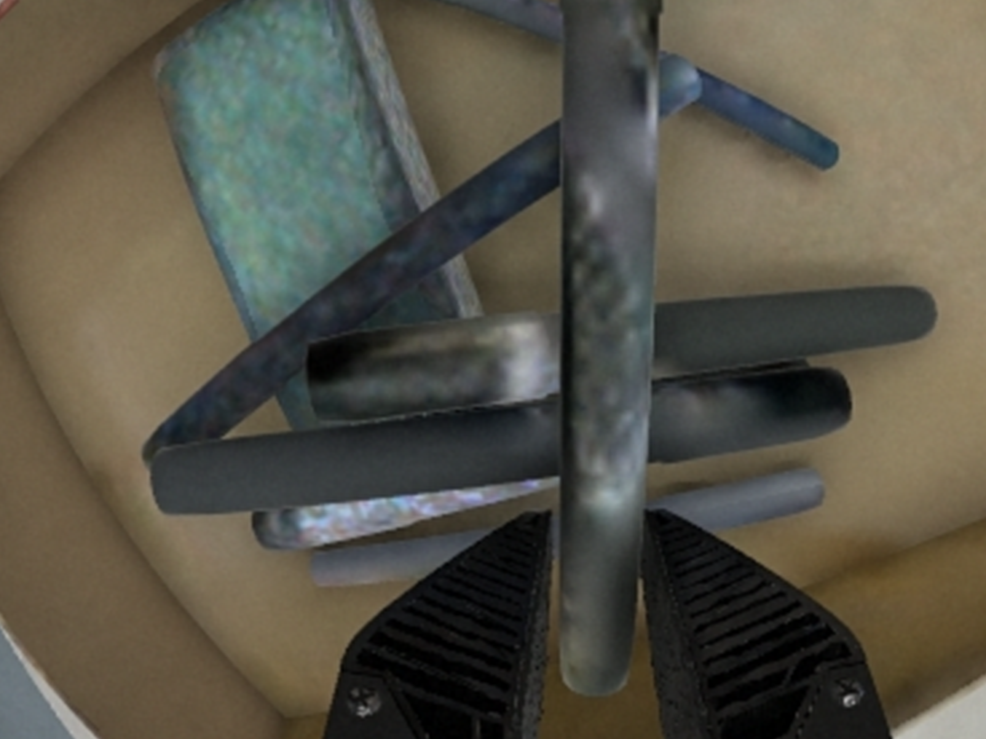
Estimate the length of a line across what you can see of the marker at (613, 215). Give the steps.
Physical span ≈ 1.4 cm
Edge pixels: (559, 215), (655, 215)
Span in the image = 655 - 559 = 96 px
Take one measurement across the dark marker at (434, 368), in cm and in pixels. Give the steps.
Physical span ≈ 1.5 cm
Edge pixels: (429, 321), (440, 412)
Span in the image = sqrt((440 - 429)^2 + (412 - 321)^2) = 92 px
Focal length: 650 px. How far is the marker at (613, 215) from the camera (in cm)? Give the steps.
Distance from the camera = focal length * physical span / span in the image = 650 * 1.4 / 96 = 9.5 cm
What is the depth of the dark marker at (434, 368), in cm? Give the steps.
Distance from the camera = focal length * physical span / span in the image = 650 * 1.5 / 92 = 10.6 cm
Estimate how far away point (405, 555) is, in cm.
16.7
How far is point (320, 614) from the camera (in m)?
0.187
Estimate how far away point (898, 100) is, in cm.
13.4
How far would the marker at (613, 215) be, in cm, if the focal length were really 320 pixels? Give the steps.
Distance from the camera = focal length * physical span / span in the image = 320 * 1.4 / 96 = 4.7 cm
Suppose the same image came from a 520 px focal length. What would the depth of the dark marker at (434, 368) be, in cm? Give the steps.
Distance from the camera = focal length * physical span / span in the image = 520 * 1.5 / 92 = 8.5 cm
